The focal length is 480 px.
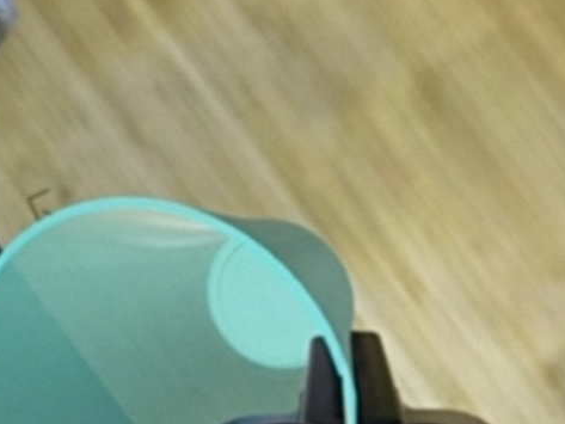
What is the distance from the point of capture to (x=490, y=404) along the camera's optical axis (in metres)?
0.23

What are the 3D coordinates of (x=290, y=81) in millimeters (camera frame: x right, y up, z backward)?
(6, 65, -242)

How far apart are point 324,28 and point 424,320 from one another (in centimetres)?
15.3

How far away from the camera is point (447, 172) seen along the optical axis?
22.7 cm

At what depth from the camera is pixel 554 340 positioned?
0.22m

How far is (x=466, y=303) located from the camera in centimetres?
23.1

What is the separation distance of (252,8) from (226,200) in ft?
0.32

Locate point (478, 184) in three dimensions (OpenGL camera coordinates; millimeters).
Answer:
(96, 13, -224)

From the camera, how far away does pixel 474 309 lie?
0.23 metres

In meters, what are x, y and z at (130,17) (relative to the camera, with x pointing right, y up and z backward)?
(-0.075, 0.100, -0.260)

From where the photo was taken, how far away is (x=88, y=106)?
0.893 ft

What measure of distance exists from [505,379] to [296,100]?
17.4 centimetres

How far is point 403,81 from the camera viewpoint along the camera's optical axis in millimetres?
228

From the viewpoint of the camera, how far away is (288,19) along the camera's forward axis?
239mm

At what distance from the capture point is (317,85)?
0.24m
